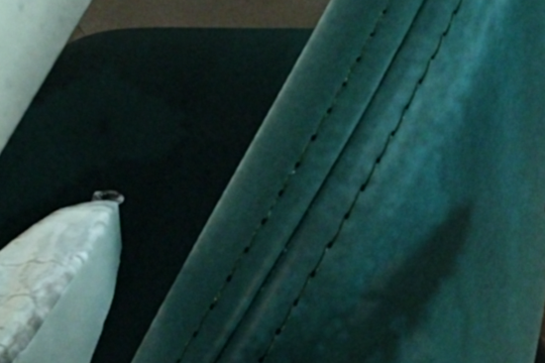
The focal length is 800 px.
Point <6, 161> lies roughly 40.8cm from the fingertips.
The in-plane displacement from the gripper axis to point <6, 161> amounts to 19.1cm to the left and 13.5cm down.
